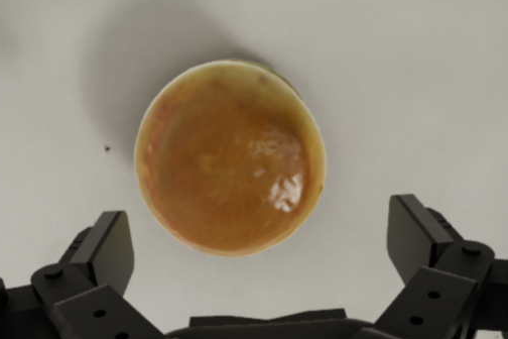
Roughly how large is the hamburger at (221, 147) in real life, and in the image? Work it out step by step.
Actual size ~ 8.2 cm
Edges: (177, 76), (280, 243)
Size in pixels = sqrt((280 - 177)**2 + (243 - 76)**2) = 196 px
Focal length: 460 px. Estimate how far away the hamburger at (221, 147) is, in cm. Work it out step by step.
Distance = focal length * actual size / size in pixels = 460 * 8.2 / 196 = 19.2 cm
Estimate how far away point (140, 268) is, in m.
0.269
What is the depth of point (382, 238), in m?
0.258
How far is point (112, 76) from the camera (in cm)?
23.0
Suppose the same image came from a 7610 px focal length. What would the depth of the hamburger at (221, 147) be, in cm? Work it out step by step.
Distance = focal length * actual size / size in pixels = 7610 * 8.2 / 196 = 318.4 cm
